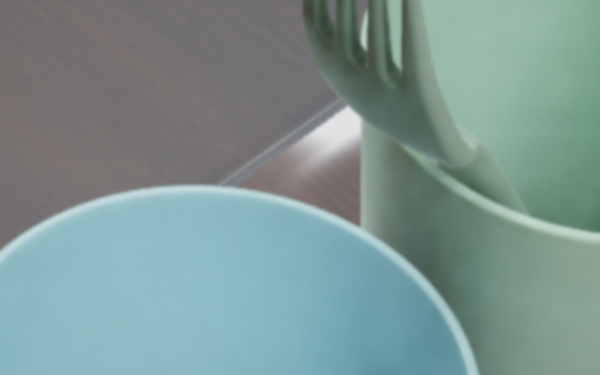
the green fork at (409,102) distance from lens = 36cm
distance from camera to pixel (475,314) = 41cm
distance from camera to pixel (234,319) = 41cm
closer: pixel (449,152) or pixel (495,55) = pixel (449,152)
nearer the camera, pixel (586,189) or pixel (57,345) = pixel (57,345)
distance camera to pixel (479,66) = 46cm
